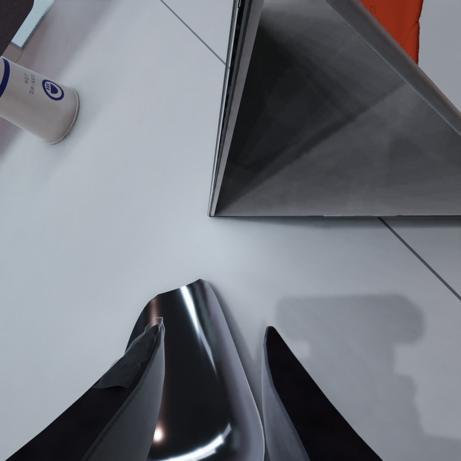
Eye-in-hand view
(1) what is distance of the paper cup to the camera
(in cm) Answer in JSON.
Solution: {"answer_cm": 38.5}
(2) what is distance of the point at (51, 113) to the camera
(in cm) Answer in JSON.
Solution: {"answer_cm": 40.3}
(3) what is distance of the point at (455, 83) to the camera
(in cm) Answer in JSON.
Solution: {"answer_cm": 9.3}
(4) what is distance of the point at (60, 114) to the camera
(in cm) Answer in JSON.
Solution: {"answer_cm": 41.0}
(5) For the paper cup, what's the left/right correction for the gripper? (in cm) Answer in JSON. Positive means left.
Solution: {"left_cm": 21.6}
